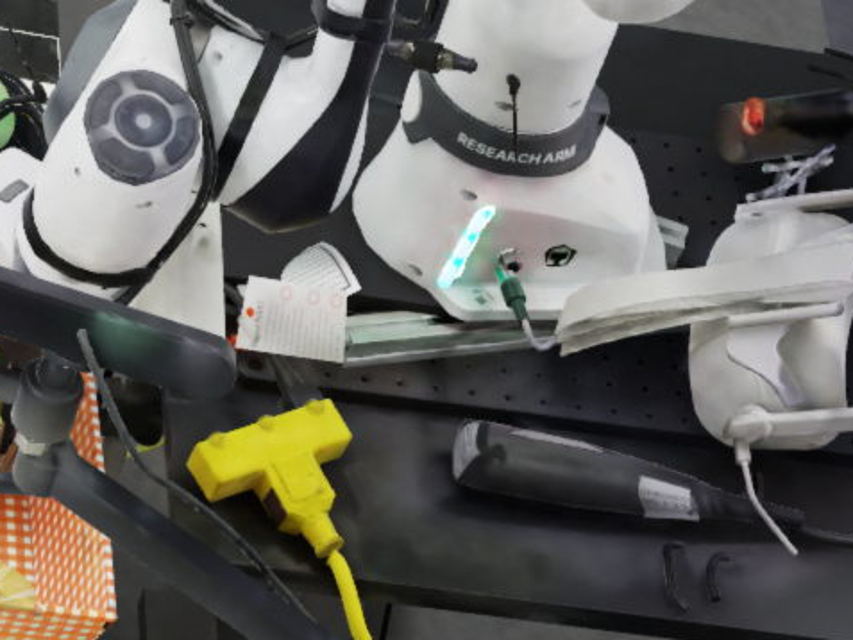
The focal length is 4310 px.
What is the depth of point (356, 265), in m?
2.931
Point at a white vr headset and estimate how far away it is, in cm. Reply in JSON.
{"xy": [753, 370], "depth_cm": 283.2}
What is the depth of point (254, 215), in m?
2.566
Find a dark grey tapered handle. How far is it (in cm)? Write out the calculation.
Position in the image: (544, 472)
Endpoints: (604, 511), (616, 452)
Size in pixels = √((616 − 604)² + (511 − 452)²) = 60 px
Actual size ≈ 4.0 cm
Distance from the camera = focal length × actual size ÷ size in pixels = 4310 × 4.0 ÷ 60 = 287.3 cm
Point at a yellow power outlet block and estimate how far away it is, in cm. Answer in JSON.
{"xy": [292, 474], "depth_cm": 280.0}
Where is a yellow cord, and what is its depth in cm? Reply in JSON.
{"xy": [342, 571], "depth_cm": 278.2}
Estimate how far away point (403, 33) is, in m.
3.188
